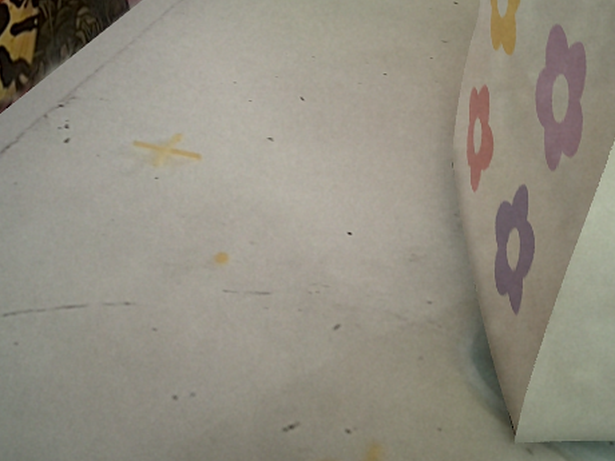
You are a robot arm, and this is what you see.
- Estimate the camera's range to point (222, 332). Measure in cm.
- 23.2 cm.
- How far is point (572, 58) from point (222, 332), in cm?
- 11.6 cm.
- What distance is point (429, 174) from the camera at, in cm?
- 28.3 cm.
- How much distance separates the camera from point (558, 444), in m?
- 0.210 m.
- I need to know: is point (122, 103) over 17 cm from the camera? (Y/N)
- Y.
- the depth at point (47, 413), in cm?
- 21.2 cm.
